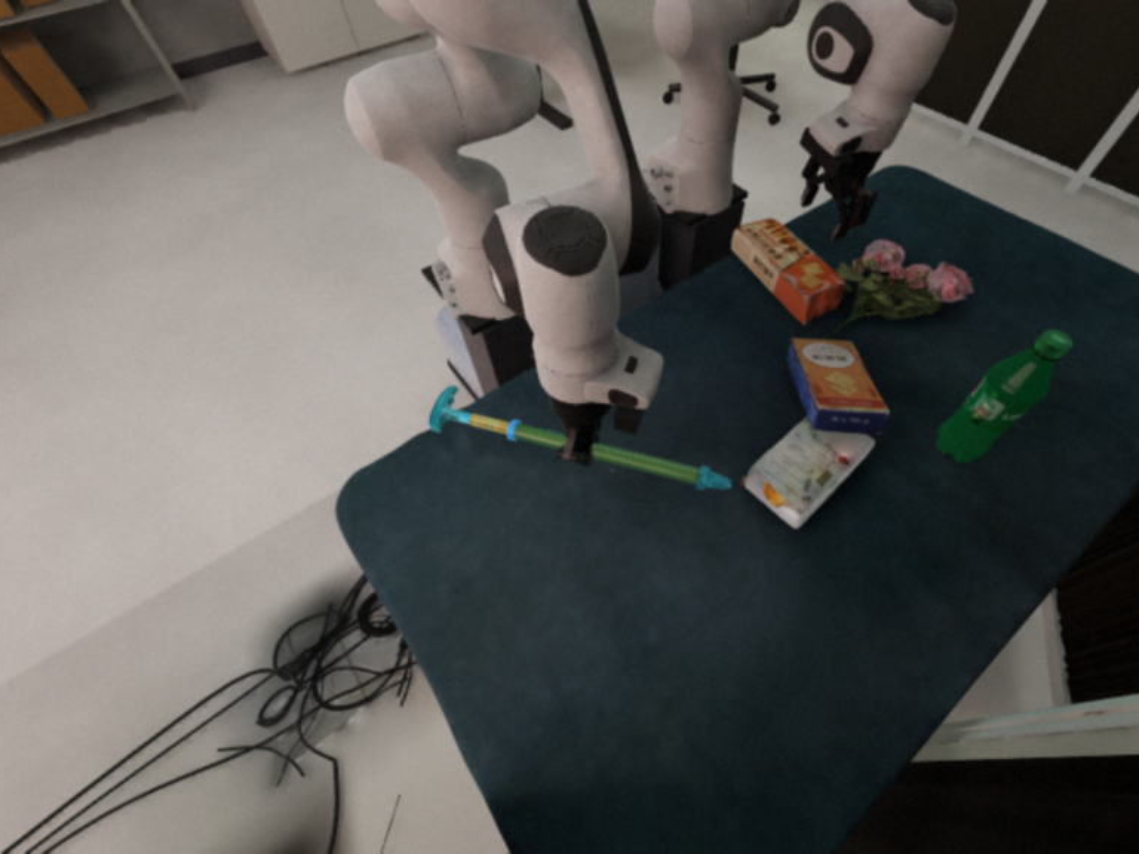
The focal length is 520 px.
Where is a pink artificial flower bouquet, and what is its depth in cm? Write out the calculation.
Location: (884, 288)
Opposite edges: (881, 240), (899, 318)
Apparent size = √((899 − 881)² + (318 − 240)²) = 80 px
Actual size ≈ 14.5 cm
Depth = focal length × actual size ÷ apparent size = 520 × 14.5 ÷ 80 = 94.2 cm
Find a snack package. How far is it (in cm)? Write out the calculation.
Location: (777, 263)
Opposite edges: (743, 224), (829, 309)
Apparent size = √((829 − 743)² + (309 − 224)²) = 121 px
Actual size ≈ 23.4 cm
Depth = focal length × actual size ÷ apparent size = 520 × 23.4 ÷ 121 = 100.6 cm
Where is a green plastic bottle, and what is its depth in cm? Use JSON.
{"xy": [976, 414], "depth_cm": 68.4}
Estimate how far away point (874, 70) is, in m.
0.701
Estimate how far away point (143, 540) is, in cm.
151.2
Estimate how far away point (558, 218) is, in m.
0.431
